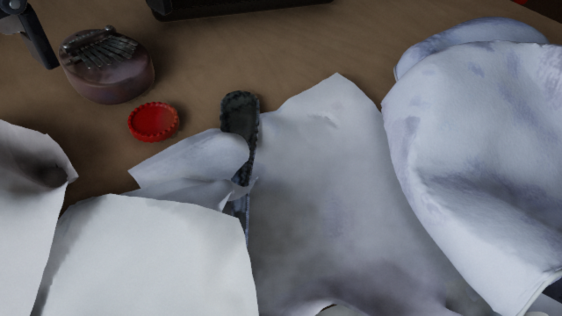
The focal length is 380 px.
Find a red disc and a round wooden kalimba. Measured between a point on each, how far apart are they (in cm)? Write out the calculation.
Red disc: pixel (158, 118), depth ≈ 24.4 cm
Round wooden kalimba: pixel (97, 66), depth ≈ 25.3 cm
Difference in the image plane ≈ 5.6 cm
Depth difference = 25.3 - 24.4 = 0.9 cm
Distance = sqrt(difference in the image plane^2 + depth difference^2) = sqrt(5.6^2 + 0.9^2) = 5.7 cm
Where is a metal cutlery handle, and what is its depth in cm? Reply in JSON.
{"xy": [238, 118], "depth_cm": 24.6}
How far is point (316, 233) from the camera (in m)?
0.203
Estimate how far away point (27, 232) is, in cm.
17.1
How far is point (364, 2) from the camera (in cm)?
35.8
